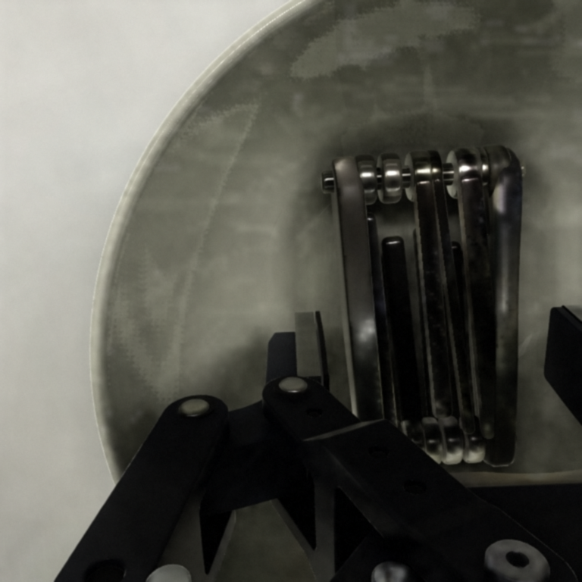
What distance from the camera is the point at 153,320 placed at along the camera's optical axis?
0.134 meters

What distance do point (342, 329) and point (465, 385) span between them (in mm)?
43

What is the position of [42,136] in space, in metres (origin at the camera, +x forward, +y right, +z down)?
(0.185, -0.075, -0.047)

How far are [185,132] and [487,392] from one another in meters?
0.107

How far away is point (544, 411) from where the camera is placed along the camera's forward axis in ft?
0.597

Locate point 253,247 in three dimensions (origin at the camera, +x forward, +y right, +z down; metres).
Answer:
(0.171, -0.010, -0.012)

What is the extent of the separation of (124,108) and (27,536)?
15.0cm

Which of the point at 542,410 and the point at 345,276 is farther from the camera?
the point at 542,410

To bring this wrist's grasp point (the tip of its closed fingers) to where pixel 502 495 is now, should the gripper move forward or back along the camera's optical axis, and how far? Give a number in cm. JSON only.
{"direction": "back", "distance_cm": 7.9}

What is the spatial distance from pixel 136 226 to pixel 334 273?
86 millimetres

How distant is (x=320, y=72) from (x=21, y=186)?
0.105 meters

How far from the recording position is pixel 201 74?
104mm

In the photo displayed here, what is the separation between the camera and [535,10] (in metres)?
0.120

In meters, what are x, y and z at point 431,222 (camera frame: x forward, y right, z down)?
(0.159, 0.036, -0.018)

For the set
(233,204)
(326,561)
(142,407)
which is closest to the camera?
(326,561)

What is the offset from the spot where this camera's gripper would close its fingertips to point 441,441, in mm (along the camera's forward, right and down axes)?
(1, 5, 29)

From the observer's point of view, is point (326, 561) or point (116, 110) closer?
point (326, 561)

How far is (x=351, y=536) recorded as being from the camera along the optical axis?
0.318ft

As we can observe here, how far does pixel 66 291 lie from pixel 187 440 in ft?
0.360

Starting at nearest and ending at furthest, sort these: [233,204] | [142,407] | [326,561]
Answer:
1. [326,561]
2. [142,407]
3. [233,204]

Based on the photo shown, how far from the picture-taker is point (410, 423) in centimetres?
17.3

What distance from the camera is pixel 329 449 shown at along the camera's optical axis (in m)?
0.091

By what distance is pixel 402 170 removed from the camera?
6.21 inches

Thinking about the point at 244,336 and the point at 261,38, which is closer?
the point at 261,38

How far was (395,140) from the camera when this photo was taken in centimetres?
17.2

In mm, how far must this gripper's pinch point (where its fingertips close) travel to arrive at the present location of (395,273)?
19

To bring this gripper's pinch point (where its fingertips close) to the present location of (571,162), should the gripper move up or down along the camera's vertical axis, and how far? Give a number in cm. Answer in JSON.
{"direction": "up", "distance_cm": 4.7}
